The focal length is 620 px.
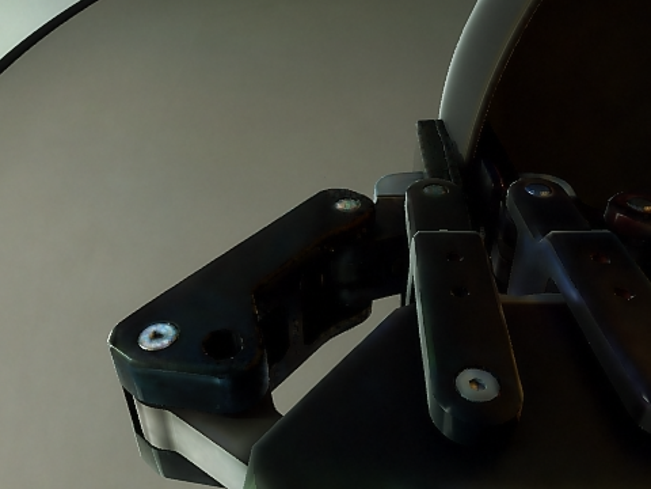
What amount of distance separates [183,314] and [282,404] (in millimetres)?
521

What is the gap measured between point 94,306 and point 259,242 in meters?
0.610

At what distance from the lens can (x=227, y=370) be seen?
0.275ft

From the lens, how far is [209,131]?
813 mm

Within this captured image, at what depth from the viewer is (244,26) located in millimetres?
938

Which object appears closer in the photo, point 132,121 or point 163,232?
point 163,232

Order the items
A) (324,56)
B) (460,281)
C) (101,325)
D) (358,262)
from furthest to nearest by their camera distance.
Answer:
(324,56), (101,325), (358,262), (460,281)

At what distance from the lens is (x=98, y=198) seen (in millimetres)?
754

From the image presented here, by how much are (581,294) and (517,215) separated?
3.2 centimetres

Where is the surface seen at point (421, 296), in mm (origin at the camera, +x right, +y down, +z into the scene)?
(14, 8, 91)

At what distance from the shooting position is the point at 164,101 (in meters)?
0.850

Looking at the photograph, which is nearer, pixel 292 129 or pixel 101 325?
pixel 101 325

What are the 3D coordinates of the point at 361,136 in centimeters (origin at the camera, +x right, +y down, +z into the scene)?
(4.6, -13.8, 79.6)

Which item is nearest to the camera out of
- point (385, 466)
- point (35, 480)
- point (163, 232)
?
point (385, 466)

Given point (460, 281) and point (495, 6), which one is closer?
point (460, 281)

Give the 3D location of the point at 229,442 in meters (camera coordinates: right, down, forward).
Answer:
(-0.013, 0.027, 0.085)

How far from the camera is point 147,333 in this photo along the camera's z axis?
9.0 centimetres

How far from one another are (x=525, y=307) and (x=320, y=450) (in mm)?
43

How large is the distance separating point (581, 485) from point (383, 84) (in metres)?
0.819

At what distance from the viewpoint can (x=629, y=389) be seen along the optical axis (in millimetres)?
77

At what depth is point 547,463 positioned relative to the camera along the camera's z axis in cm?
7.3

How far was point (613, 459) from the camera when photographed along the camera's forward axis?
0.240ft

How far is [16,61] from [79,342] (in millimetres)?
498
